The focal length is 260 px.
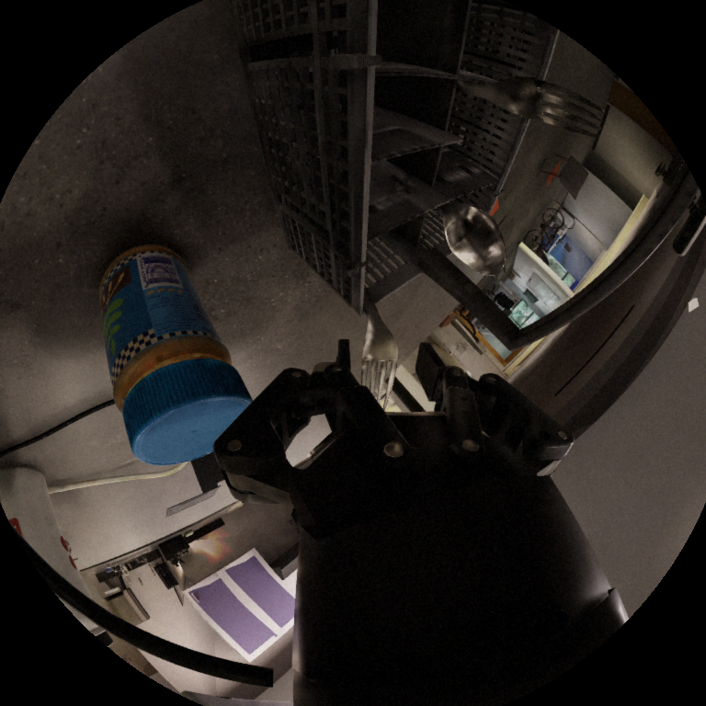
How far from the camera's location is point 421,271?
193 millimetres

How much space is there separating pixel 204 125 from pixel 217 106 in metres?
0.015

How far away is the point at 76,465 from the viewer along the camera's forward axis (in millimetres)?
197

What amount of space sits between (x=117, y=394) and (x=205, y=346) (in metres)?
0.054

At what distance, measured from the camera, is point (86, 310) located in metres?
0.124

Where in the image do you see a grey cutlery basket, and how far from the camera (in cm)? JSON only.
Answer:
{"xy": [390, 133], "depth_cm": 9.6}

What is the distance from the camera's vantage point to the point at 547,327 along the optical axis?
0.123 m

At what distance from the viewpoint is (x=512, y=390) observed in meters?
0.110

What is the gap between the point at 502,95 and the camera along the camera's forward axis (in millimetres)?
63

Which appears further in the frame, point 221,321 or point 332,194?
point 221,321

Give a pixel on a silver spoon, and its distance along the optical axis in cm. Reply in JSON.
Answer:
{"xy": [468, 232], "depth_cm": 14.5}

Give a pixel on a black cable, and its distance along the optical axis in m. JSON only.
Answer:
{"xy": [100, 407], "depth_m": 0.180}

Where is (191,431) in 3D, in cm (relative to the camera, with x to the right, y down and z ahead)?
(-8.3, 4.0, 11.4)

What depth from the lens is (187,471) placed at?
48.4cm

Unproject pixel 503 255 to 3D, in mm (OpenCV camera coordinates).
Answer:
(90, -59, 134)

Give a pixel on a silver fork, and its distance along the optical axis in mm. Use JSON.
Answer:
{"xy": [383, 341], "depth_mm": 168}

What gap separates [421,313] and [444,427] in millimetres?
710

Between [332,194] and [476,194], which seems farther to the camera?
[476,194]

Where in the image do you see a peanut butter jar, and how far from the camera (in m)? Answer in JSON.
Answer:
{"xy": [176, 322], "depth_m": 0.109}

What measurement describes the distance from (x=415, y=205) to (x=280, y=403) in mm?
126

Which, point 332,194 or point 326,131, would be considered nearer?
point 326,131

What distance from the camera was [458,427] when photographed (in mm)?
81
